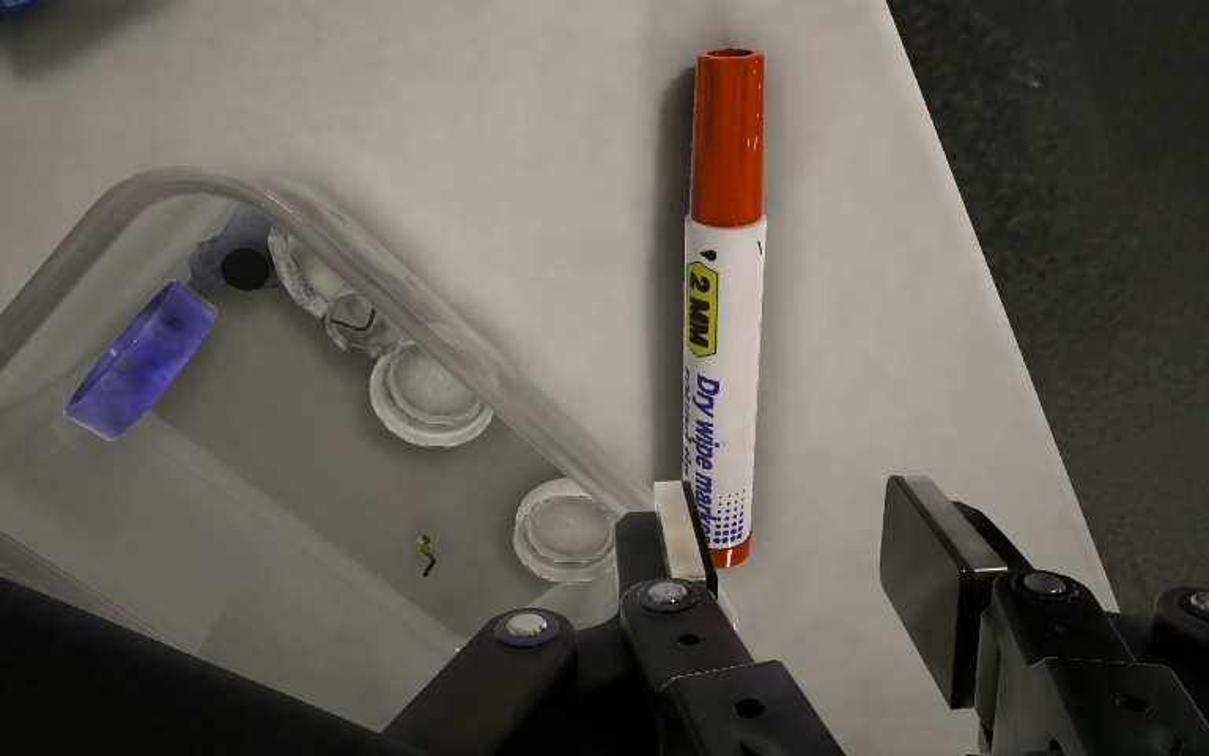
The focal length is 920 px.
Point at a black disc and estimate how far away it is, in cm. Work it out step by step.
Position in the image: (254, 270)
Edges: (229, 252), (262, 285)
Span in the image = √((262 − 229)² + (285 − 252)²) = 47 px
Real span ≈ 1.1 cm
Distance = focal length × real span / span in the image = 920 × 1.1 / 47 = 21.5 cm
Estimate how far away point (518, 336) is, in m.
0.241
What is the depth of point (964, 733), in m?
0.315
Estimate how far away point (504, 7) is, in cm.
20.3
